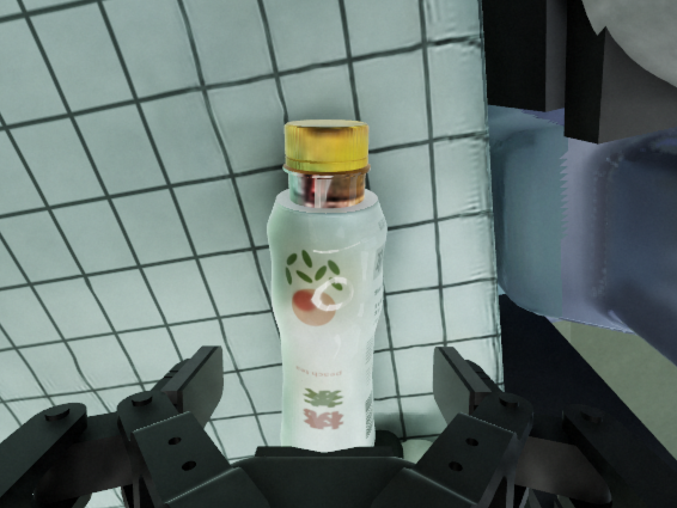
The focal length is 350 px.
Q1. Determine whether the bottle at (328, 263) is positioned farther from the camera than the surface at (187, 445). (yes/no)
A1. Yes.

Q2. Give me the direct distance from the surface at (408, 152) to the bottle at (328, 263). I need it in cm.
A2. Just about 8.1 cm.

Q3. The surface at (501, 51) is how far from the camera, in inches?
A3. About 8.6 in.

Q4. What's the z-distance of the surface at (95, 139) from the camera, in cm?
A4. Somewhere near 18.7 cm.

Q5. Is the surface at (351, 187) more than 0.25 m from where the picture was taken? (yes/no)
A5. No.

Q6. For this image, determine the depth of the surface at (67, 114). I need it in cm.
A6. 18.2 cm, roughly.

